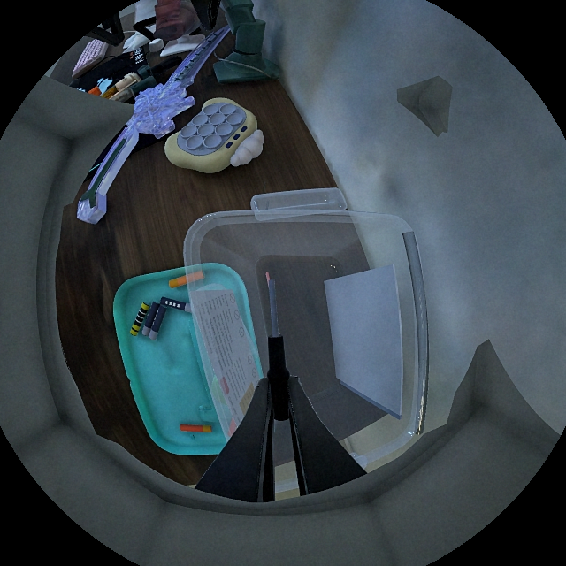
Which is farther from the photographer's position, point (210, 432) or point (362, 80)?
point (210, 432)

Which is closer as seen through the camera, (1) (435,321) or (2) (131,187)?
(1) (435,321)

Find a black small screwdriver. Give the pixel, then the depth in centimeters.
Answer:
[278,395], 9.1 centimeters

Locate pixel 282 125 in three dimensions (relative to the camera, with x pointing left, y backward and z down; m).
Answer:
(0.001, -0.266, -0.234)

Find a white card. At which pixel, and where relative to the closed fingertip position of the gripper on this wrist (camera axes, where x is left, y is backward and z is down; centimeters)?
[356, 317], offset (-7.7, -11.5, -1.4)

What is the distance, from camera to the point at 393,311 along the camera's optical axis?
16.4cm

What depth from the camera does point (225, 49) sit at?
0.837 ft

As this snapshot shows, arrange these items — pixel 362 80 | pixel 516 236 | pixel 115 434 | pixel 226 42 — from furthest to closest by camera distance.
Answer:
pixel 226 42, pixel 115 434, pixel 362 80, pixel 516 236

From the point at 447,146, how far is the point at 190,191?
27.8cm

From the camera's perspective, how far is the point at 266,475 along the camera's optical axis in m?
0.067

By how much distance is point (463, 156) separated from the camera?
10.4 centimetres

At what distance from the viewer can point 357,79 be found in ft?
0.497

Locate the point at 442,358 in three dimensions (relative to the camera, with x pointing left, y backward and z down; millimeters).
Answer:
(-190, -201, 90)

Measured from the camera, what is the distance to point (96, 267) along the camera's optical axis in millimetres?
219

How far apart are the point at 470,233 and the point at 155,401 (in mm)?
387

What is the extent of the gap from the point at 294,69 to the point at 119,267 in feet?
1.298

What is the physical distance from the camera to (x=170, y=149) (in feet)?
0.650

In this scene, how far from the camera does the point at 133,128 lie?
0.645 ft

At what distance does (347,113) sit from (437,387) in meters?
0.368
